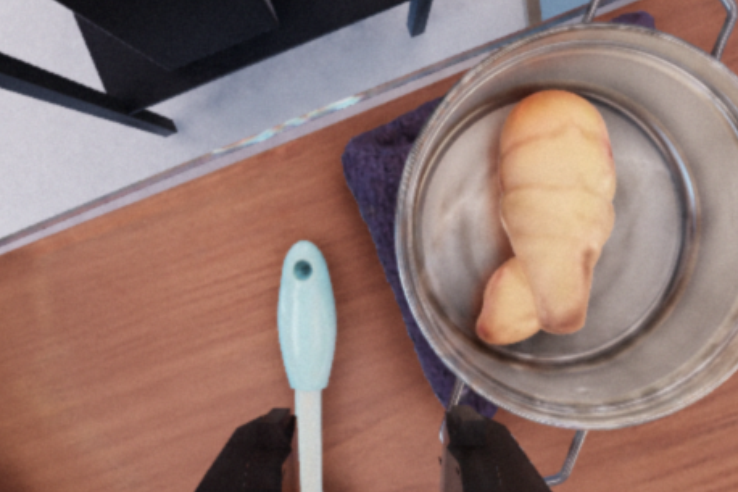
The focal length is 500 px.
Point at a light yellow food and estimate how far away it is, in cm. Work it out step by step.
Pixel: (540, 158)
Edges: (537, 332), (568, 92)
Size in pixels = sqrt((568 - 537)^2 + (332 - 92)^2) = 242 px
Physical size ≈ 6.7 cm
Depth = focal length * physical size / size in pixels = 500 * 6.7 / 242 = 13.8 cm
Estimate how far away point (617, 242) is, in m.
0.152
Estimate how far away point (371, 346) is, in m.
0.171
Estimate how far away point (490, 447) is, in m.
0.089
